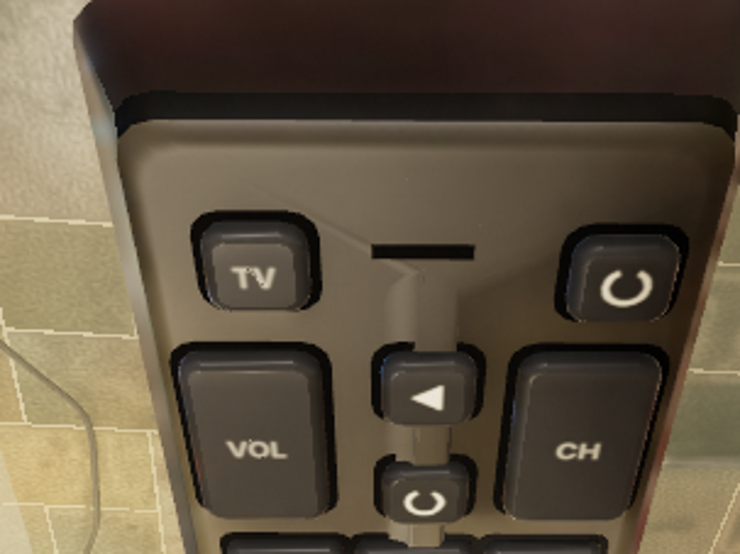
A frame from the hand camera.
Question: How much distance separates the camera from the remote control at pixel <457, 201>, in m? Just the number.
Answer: 0.066

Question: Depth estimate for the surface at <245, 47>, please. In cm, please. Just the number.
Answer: 6.5

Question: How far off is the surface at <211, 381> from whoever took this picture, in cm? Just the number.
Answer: 7.5

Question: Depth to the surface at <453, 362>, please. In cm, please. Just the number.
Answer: 7.4

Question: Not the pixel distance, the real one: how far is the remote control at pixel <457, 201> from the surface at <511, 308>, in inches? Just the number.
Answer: 0.4

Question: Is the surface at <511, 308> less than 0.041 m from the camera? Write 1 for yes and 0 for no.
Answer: 0

